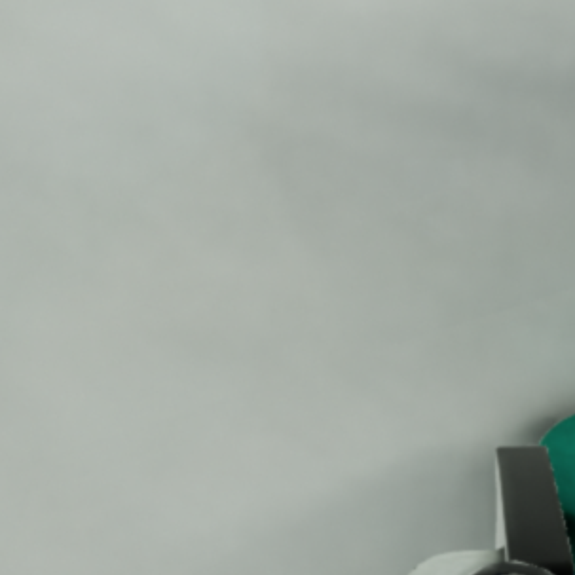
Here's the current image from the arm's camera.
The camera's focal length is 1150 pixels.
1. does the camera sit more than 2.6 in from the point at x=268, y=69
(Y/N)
Y
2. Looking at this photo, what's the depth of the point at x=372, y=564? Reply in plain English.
The depth is 8.0 in.
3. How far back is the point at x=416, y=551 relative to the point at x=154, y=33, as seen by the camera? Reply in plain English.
The gap is 1.9 in.
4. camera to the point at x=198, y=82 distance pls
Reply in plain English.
Roughly 6.1 in from the viewpoint.
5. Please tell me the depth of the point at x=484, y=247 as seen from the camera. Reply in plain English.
Roughly 6.5 in from the viewpoint.
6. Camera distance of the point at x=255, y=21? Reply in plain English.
I'd say 5.9 in.
